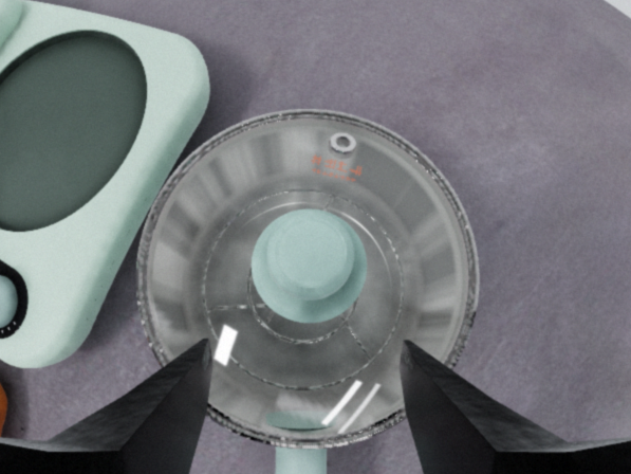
For this image, determine the depth of the green breakfast machine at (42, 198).
(1) 77 centimeters (2) 135 centimeters (3) 44 centimeters (4) 25 centimeters
-> (4)
Give the straight-line distance between point (359, 455) and the tool tip.
(1) 11 centimeters (2) 30 centimeters (3) 7 centimeters (4) 18 centimeters
-> (4)
up/down in my cam frame to face the green breakfast machine
(1) down (2) up
-> (2)
Point (156, 94): still ahead of the fingertips after they advance 7.9 centimeters in the direction they face?
(1) No (2) Yes
-> (2)
Quick one: in the hand's frame, is point (156, 94) up or down from the tool line, and how far?
(1) up by 8 centimeters (2) down by 8 centimeters
-> (1)
Is the green breakfast machine to the gripper's left or to its right?
(1) left (2) right
-> (1)
Measure the sideways offset of point (156, 94) from the jaws.
(1) left by 9 centimeters (2) right by 9 centimeters
-> (1)
